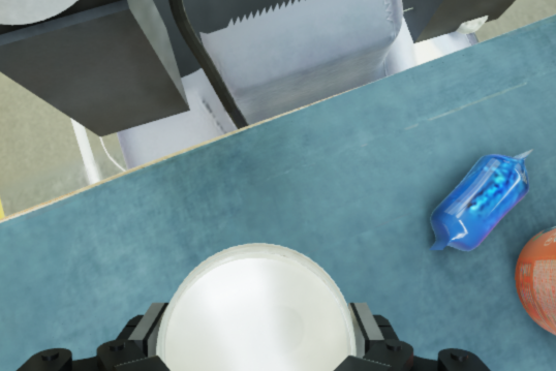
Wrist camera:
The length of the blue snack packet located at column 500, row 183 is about 105 mm.
